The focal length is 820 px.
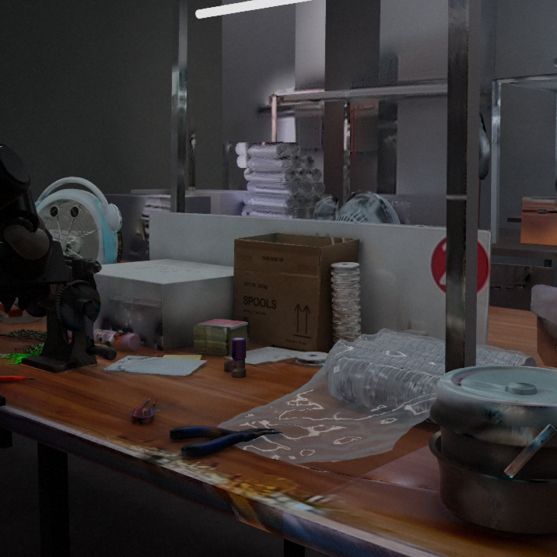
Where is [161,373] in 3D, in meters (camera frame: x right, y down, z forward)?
(-0.171, 0.138, 1.210)

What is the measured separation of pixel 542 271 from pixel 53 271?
1.336 meters

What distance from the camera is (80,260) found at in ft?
4.038

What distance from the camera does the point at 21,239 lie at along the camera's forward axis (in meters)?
0.938

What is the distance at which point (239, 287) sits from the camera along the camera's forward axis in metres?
1.440

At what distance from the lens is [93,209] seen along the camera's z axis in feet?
5.555

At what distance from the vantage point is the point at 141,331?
55.01 inches

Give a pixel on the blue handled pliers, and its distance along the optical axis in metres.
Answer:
[218, 442], 0.876 metres

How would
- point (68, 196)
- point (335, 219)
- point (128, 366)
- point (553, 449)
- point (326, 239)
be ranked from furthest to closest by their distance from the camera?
point (68, 196) → point (335, 219) → point (326, 239) → point (128, 366) → point (553, 449)

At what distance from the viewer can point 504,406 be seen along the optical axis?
0.659 metres

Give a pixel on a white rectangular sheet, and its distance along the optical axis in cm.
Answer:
[179, 366], 124.6 cm

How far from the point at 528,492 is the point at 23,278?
2.141 feet

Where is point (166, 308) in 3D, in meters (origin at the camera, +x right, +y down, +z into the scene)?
(-0.184, 0.049, 1.358)

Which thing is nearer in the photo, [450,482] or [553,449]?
[553,449]

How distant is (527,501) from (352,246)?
753 millimetres

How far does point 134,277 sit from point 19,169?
539mm

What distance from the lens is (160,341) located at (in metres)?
1.364

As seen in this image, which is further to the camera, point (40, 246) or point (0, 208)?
point (40, 246)

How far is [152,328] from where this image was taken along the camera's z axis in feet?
4.513
